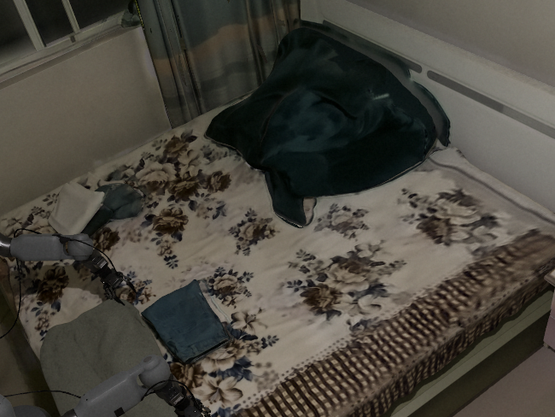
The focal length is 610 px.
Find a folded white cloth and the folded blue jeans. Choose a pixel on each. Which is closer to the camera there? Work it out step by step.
Folded white cloth: pixel (67, 220), depth ≈ 280.3 cm
Folded blue jeans: pixel (185, 310), depth ≈ 238.1 cm
Comparison: 238.1 < 280.3
Answer: folded blue jeans
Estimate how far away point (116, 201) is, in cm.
285.0
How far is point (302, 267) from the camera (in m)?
2.509
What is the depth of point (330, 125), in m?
2.834
